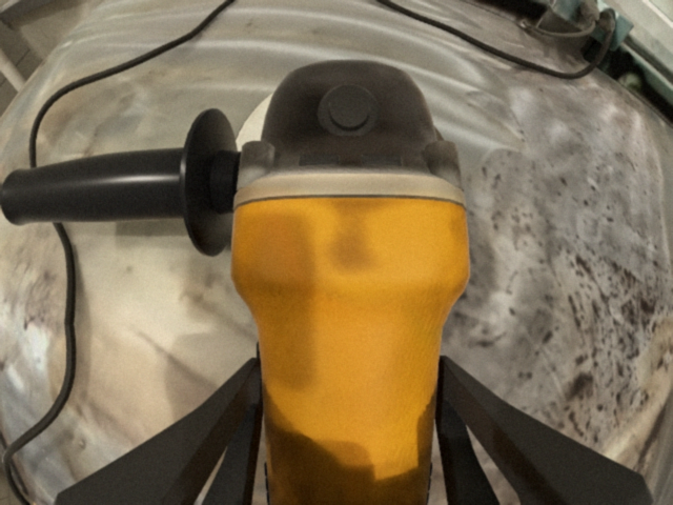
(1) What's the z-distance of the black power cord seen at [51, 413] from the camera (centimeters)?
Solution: Somewhere near 12.1 cm.
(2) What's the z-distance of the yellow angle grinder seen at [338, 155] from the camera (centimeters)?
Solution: Somewhere near 8.0 cm.
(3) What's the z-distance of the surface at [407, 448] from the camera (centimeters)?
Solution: Somewhere near 6.8 cm.
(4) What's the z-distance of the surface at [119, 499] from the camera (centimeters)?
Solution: Somewhere near 2.9 cm.
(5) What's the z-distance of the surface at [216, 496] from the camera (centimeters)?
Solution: Somewhere near 6.6 cm.
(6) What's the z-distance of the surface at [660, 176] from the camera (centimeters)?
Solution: Somewhere near 21.8 cm.
